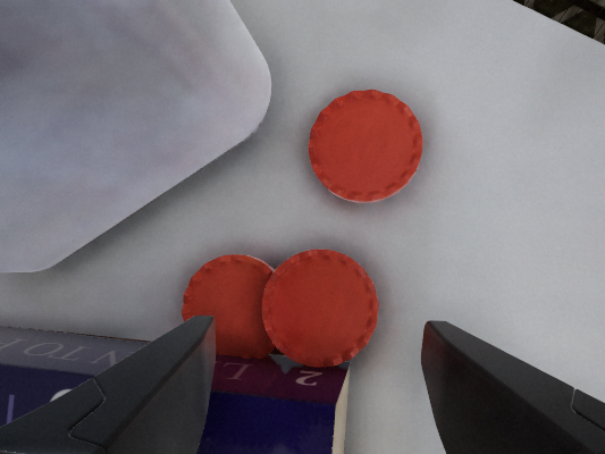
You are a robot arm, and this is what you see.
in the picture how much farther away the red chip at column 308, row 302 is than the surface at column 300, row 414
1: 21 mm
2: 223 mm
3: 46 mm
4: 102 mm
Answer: 1
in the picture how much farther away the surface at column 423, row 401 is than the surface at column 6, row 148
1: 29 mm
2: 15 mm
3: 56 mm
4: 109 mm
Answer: 3
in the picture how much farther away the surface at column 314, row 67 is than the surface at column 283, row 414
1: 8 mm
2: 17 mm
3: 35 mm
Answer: 3
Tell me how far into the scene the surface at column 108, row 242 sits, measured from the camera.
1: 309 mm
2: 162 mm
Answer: 2
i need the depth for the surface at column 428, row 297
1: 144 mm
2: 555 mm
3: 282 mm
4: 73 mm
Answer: 1
